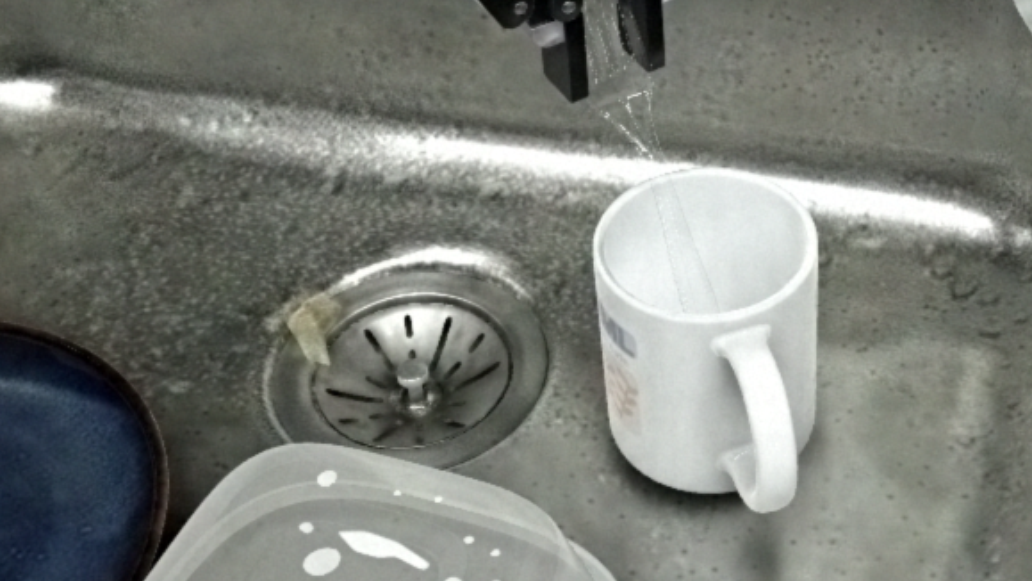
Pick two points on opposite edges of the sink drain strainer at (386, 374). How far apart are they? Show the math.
Real size: about 8.1 cm
Endpoints: (317, 370), (507, 382)
Apparent size = sqrt((507 - 317)^2 + (382 - 370)^2) = 190 px
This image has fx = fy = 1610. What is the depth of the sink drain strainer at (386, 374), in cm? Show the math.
Distance from the camera = focal length * real size / apparent size = 1610 * 8.1 / 190 = 68.6 cm
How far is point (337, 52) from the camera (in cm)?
73.4
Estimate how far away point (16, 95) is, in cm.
77.5
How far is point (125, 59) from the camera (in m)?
0.768
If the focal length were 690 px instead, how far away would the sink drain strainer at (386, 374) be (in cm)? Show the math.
Distance from the camera = focal length * real size / apparent size = 690 * 8.1 / 190 = 29.4 cm
